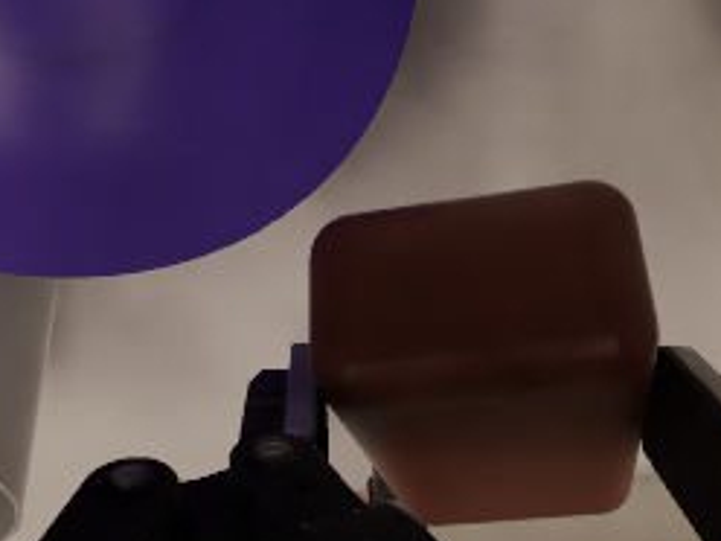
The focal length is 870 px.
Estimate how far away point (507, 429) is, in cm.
14.8
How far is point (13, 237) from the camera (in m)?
0.27
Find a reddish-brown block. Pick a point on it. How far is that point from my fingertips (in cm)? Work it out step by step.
Where the fingertips would meet: at (477, 385), depth ≈ 16.8 cm
Reddish-brown block: at (423, 306), depth ≈ 13.4 cm
Ahead = object depth - fingertip depth = 13.4 - 16.8 = -3.4 cm
Right of the fingertips ≈ -1.4 cm
Down from the fingertips ≈ -1.5 cm
Straight-line distance = √(ahead² + right² + down²) = √((-3.4)² + (-1.4)² + (-1.5)²) = 4.0 cm
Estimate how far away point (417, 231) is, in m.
0.14
